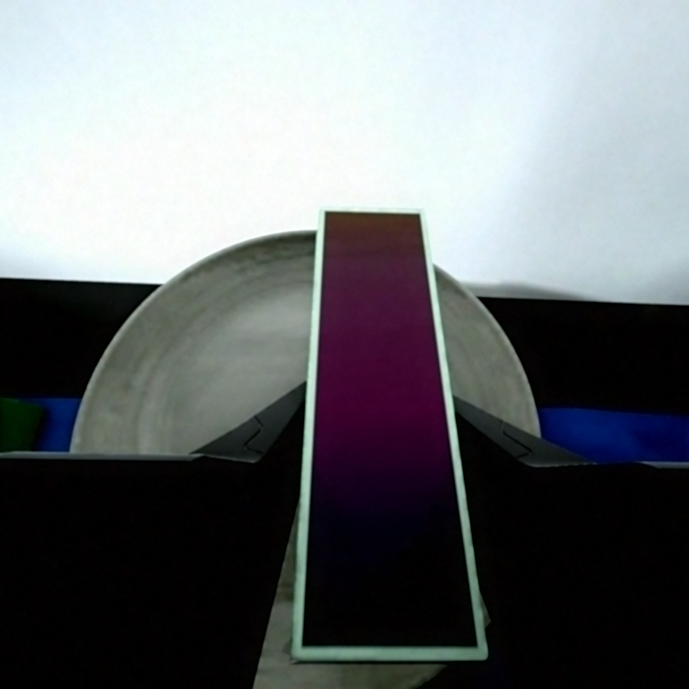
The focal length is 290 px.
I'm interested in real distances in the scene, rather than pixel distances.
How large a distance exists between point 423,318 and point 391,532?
0.054 m

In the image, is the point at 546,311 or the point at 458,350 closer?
the point at 458,350

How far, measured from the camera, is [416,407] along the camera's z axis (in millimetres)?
73

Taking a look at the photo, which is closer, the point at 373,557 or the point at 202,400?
the point at 373,557

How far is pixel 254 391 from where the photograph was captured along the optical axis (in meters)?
0.153

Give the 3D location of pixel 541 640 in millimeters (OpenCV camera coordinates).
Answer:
(34, 51, 51)

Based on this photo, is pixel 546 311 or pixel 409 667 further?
pixel 546 311

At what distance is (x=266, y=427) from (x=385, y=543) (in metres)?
0.036

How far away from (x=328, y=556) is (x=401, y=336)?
0.054 m

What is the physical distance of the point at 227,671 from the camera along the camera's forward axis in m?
0.047

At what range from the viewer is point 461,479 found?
0.219 ft

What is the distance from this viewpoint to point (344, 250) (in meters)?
0.094

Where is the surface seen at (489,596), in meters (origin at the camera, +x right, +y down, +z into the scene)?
(0.032, 0.056, 0.065)

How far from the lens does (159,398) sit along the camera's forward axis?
0.148 m

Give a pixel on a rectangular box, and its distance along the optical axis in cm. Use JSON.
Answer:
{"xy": [392, 580], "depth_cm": 5.9}

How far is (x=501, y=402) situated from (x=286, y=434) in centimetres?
12.1

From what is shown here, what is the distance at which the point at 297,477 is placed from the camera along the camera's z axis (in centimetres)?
8.1

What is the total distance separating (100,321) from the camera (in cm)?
17.1
